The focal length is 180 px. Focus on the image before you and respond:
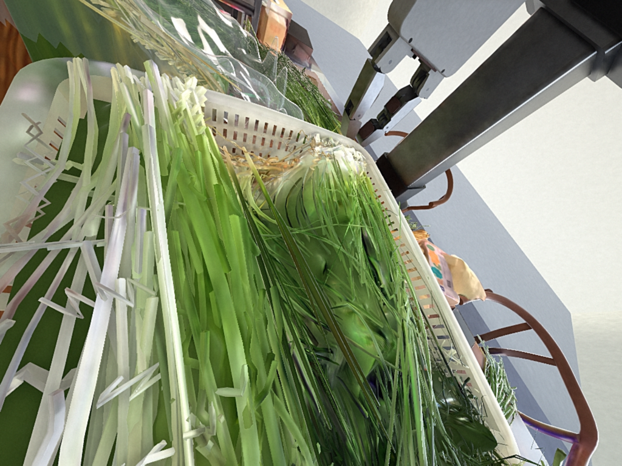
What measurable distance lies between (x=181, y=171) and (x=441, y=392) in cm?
31.9

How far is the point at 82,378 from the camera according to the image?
0.06 meters

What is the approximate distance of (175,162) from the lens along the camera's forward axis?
102mm

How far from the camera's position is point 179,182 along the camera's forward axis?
10.0cm

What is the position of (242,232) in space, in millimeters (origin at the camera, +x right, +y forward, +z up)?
(-47, 123, 0)

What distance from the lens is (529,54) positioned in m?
0.32

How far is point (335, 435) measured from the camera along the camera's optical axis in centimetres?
14.5

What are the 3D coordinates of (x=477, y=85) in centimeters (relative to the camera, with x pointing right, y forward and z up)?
(34.8, 37.7, 30.9)

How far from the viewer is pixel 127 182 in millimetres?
88

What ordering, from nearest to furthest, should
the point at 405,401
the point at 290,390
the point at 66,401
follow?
the point at 66,401 < the point at 290,390 < the point at 405,401

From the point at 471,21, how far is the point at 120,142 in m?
0.42

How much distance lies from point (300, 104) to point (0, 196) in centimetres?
42.7

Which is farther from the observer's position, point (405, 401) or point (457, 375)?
point (457, 375)

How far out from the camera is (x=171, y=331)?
72 millimetres

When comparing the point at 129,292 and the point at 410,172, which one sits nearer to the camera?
the point at 129,292

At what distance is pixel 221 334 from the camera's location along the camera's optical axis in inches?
3.36

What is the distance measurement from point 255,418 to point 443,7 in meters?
0.42
